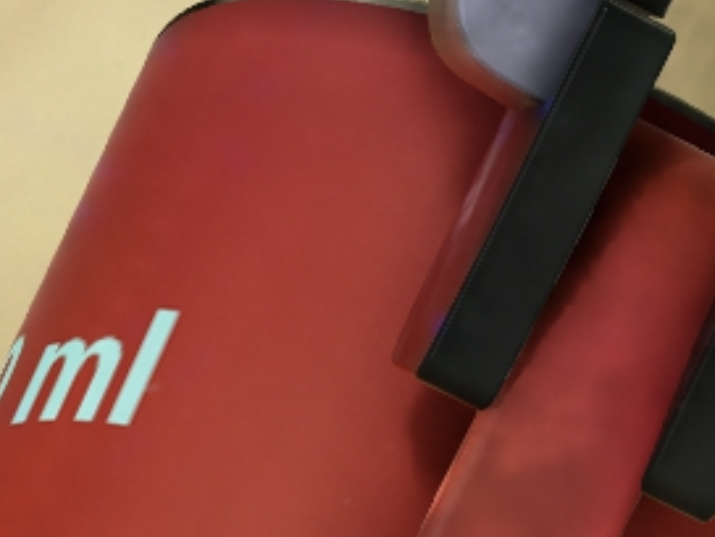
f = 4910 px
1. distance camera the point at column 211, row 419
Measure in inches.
18.0 inches.
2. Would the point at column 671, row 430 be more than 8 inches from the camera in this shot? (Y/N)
Y.
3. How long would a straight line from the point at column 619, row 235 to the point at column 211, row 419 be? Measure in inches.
1.8 inches.
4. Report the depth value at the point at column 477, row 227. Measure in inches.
17.0 inches.
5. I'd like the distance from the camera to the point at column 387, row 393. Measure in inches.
17.9 inches.
